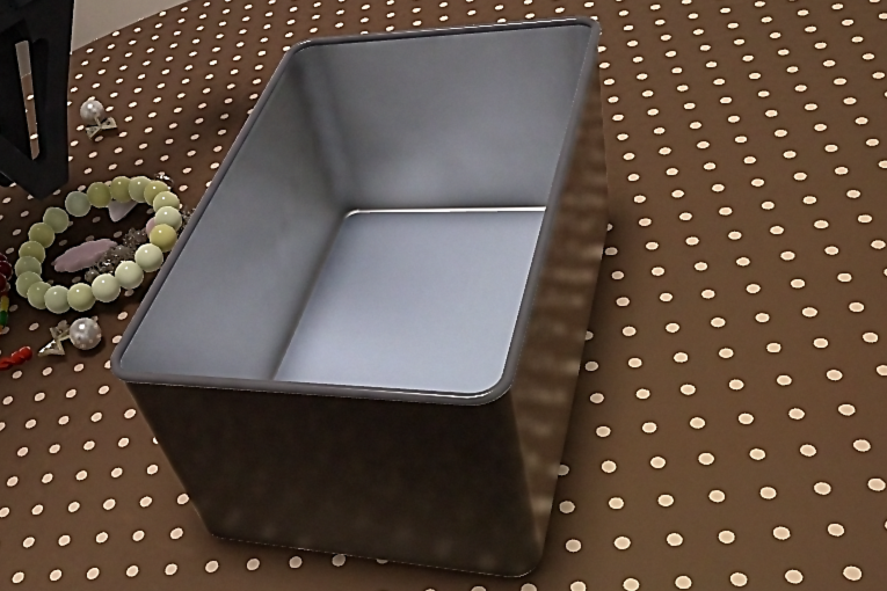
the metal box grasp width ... 117 millimetres
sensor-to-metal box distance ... 330 millimetres
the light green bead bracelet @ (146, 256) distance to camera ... 365 millimetres
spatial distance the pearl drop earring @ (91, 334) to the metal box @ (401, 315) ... 108 millimetres
